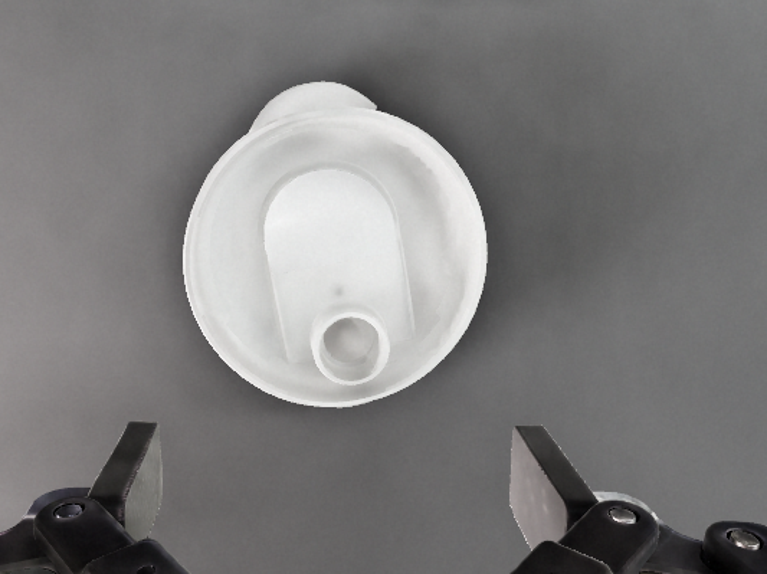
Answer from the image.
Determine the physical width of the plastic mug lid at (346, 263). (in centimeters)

8.5 cm

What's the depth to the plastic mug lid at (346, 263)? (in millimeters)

213 mm

